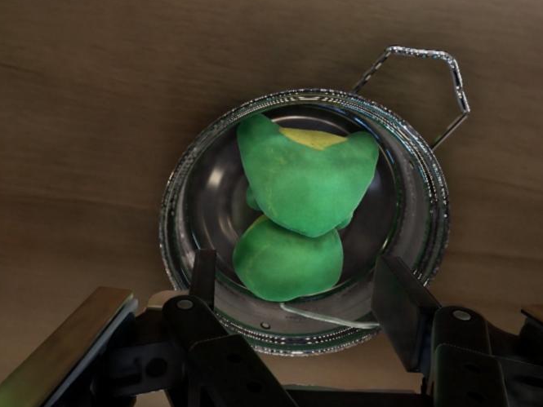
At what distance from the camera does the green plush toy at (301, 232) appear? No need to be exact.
Depth: 16cm.
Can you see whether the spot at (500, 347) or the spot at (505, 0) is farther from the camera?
The spot at (505, 0) is the more distant one.
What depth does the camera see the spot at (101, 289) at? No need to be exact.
That's 11cm.
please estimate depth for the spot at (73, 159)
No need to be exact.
18cm from the camera.
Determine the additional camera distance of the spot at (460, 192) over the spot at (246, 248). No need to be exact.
Estimated 3cm.
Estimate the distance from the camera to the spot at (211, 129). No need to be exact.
The depth is 15cm.
